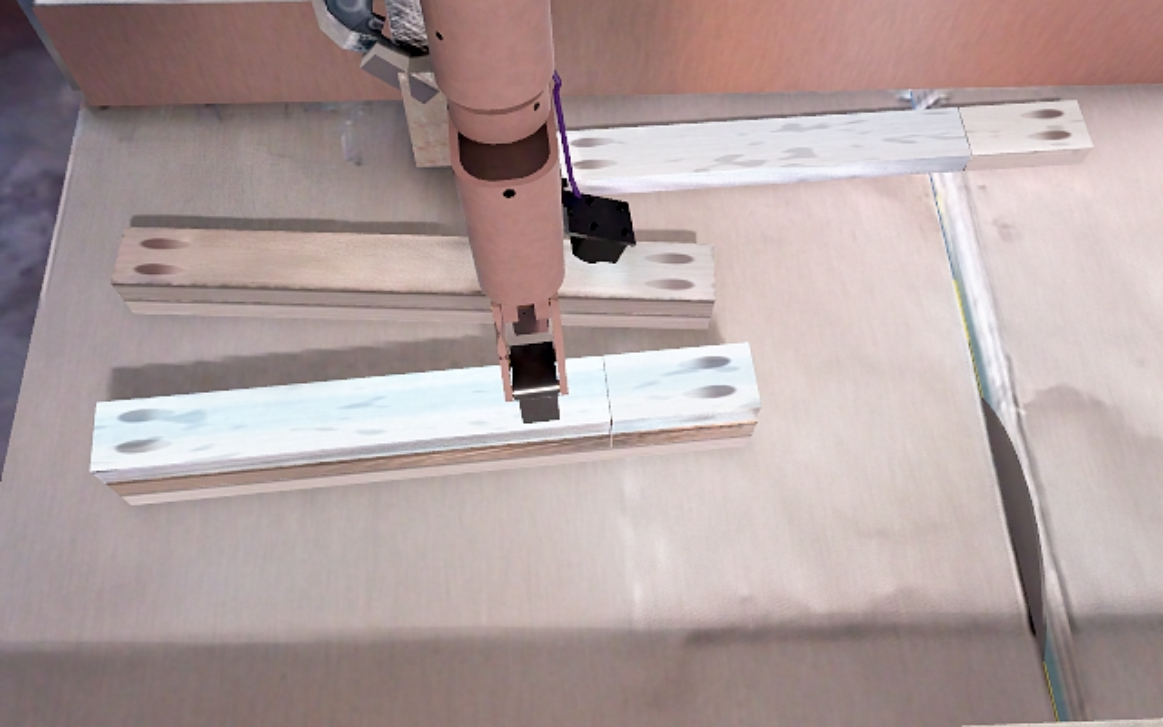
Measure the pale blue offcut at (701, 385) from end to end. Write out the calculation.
Real span ≈ 8.9 cm
Endpoints: (607, 394), (755, 380)
Apparent span = √((755 − 607)² + (394 − 380)²) = 149 px
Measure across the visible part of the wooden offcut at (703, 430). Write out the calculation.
Real span ≈ 8.9 cm
Endpoints: (610, 440), (755, 426)
Apparent span = √((755 − 610)² + (440 − 426)²) = 146 px
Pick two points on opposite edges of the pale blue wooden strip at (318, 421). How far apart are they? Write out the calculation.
Real span ≈ 29.7 cm
Endpoints: (92, 443), (606, 395)
Apparent span = √((606 − 92)² + (443 − 395)²) = 516 px
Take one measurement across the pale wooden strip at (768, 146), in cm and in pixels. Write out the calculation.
Real span ≈ 4.6 cm
Endpoints: (767, 120), (771, 183)
Apparent span = √((771 − 767)² + (183 − 120)²) = 63 px
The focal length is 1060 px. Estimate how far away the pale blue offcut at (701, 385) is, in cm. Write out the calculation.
Depth = focal length × real span ÷ apparent span = 1060 × 8.9 ÷ 149 = 63.3 cm
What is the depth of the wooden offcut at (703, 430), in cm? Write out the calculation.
Depth = focal length × real span ÷ apparent span = 1060 × 8.9 ÷ 146 = 64.6 cm
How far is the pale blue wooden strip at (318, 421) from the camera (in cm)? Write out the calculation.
Depth = focal length × real span ÷ apparent span = 1060 × 29.7 ÷ 516 = 61.0 cm
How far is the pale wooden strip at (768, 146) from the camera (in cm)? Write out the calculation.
Depth = focal length × real span ÷ apparent span = 1060 × 4.6 ÷ 63 = 77.4 cm
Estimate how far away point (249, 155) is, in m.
0.770
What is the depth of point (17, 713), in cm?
60.1
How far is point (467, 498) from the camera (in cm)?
66.0
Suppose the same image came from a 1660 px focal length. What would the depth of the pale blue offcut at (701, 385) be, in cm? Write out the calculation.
Depth = focal length × real span ÷ apparent span = 1660 × 8.9 ÷ 149 = 99.2 cm
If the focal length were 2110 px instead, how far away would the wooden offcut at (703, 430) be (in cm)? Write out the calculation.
Depth = focal length × real span ÷ apparent span = 2110 × 8.9 ÷ 146 = 128.6 cm
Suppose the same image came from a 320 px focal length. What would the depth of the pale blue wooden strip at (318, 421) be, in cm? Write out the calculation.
Depth = focal length × real span ÷ apparent span = 320 × 29.7 ÷ 516 = 18.4 cm
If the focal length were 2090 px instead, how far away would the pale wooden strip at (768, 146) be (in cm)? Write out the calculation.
Depth = focal length × real span ÷ apparent span = 2090 × 4.6 ÷ 63 = 152.6 cm
